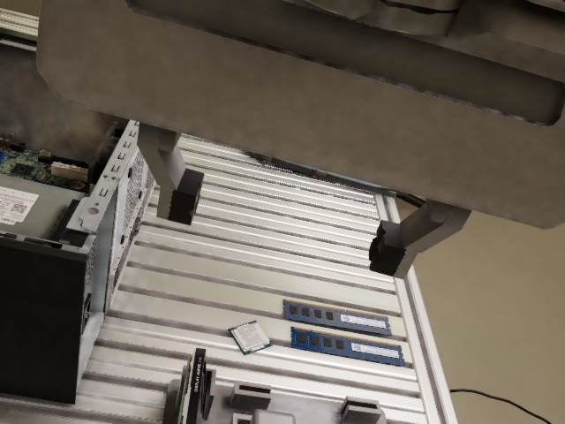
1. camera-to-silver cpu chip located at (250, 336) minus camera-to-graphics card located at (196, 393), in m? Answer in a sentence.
The depth of the silver cpu chip located at (250, 336) minus the depth of the graphics card located at (196, 393) comes out to 0.164 m.
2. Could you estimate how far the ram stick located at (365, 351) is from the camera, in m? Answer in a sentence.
The ram stick located at (365, 351) is at a depth of 0.641 m.
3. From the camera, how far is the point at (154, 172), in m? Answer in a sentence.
Relative to the camera, the point at (154, 172) sits at a depth of 0.219 m.
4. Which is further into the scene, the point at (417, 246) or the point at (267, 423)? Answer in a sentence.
Comparing how far the point at (417, 246) and the point at (267, 423) are from the camera, the farther is the point at (267, 423).
